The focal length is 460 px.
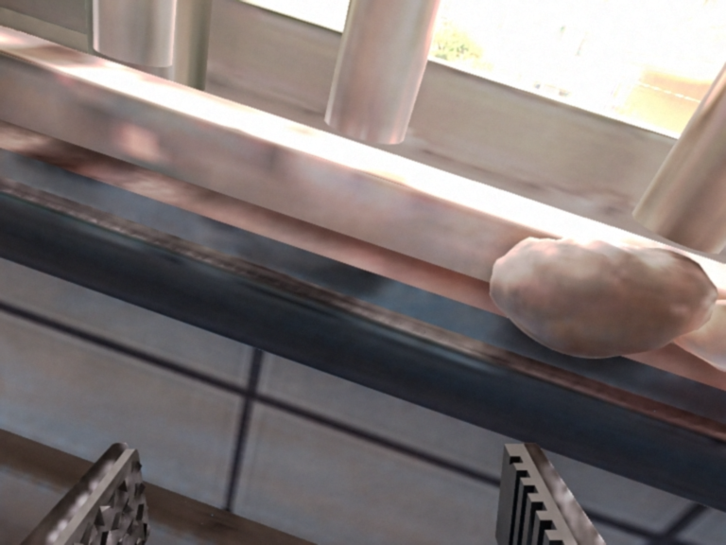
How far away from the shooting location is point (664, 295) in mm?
106

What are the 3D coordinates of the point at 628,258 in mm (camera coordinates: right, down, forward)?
(63, -3, 108)

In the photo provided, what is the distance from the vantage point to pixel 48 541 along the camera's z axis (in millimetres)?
72

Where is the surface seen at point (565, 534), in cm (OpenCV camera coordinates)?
(3.2, 4.2, 7.3)

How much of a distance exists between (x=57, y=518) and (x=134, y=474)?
0.058 feet

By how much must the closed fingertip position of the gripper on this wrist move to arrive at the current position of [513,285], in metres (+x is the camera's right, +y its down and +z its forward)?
(0.046, -0.044, 0.017)

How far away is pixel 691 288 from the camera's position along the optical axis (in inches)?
4.35

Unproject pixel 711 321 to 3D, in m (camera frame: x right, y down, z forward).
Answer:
(0.089, 0.012, 0.117)

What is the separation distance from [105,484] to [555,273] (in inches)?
4.07

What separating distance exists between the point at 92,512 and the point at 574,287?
0.349 feet

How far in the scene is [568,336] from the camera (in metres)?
0.109

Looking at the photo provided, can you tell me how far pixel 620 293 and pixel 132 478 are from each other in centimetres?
11.2

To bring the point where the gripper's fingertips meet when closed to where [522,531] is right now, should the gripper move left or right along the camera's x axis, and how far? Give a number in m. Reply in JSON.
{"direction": "right", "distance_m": 0.038}

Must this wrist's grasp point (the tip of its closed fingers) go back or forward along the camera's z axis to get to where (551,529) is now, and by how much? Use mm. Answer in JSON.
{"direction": "back", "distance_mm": 22}

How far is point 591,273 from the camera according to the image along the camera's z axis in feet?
0.345

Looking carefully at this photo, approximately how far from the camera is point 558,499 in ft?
0.264

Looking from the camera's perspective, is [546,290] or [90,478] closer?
[90,478]

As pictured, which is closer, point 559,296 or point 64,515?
point 64,515

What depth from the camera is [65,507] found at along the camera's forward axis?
0.078m

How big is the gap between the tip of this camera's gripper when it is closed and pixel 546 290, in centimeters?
6.8

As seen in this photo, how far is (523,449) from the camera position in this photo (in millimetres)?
93

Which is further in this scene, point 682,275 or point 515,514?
point 682,275

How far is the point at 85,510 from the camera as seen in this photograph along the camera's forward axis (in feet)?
0.259
